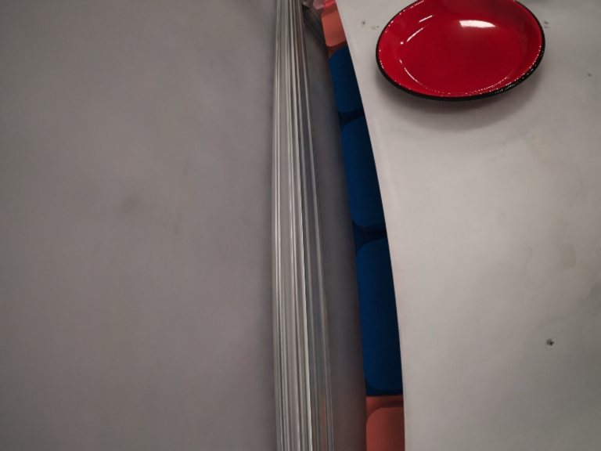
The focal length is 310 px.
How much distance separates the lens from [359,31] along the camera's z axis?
0.481 meters

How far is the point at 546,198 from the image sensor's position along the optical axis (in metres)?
0.242

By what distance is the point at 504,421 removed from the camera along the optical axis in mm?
199

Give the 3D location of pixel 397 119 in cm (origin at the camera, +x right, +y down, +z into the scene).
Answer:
(12.8, -13.9, 37.6)

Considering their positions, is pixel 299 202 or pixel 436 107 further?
pixel 299 202

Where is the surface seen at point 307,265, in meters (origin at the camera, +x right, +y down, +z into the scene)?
(0.009, 0.057, 0.439)

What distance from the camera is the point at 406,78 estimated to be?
38.0 centimetres

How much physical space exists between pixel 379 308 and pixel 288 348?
0.190 meters

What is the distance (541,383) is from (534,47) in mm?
375

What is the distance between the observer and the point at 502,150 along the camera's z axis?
0.284 meters

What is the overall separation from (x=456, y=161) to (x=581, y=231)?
159mm

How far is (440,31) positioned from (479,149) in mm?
227

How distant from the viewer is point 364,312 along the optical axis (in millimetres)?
525

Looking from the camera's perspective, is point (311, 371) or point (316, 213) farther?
point (316, 213)

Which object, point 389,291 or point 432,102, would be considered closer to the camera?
point 432,102

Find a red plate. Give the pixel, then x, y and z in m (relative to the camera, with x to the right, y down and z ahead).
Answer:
[419, 63], at (0.170, -0.232, 0.382)

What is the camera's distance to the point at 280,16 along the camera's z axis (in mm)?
768

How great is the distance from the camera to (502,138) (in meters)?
0.287
